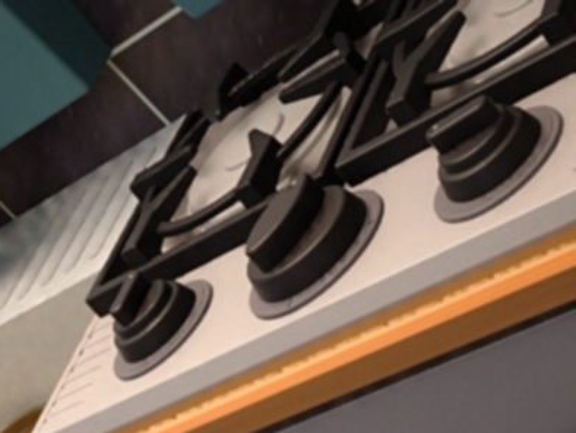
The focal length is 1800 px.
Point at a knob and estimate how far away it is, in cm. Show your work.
Location: (483, 151)
Edge pixels: (437, 174), (531, 114)
Size in pixels = √((531 - 437)² + (174 - 114)²) = 112 px
Physical size ≈ 3.4 cm
Distance from the camera = focal length × physical size / size in pixels = 1800 × 3.4 / 112 = 54.6 cm
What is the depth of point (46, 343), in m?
0.869
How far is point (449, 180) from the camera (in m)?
0.557
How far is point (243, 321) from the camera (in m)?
0.624
